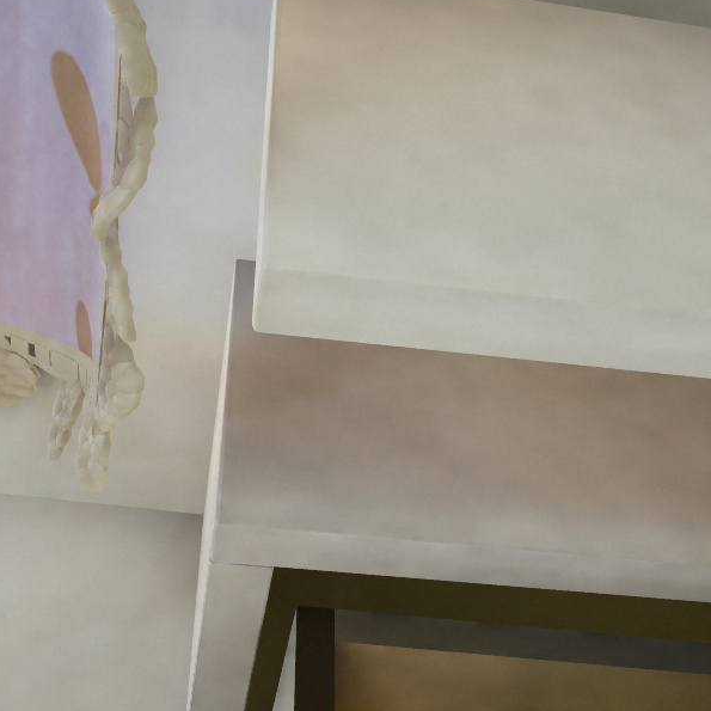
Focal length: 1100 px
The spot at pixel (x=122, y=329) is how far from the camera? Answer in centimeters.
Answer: 23.0 centimeters
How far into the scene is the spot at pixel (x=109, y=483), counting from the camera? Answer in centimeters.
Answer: 39.9 centimeters
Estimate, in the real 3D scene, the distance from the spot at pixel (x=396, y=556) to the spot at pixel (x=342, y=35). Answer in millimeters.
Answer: 123 millimeters
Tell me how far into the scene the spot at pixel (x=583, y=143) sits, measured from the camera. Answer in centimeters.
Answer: 23.2 centimeters
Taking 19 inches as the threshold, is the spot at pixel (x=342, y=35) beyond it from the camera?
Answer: No
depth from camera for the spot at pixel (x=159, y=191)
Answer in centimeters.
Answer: 31.7 centimeters
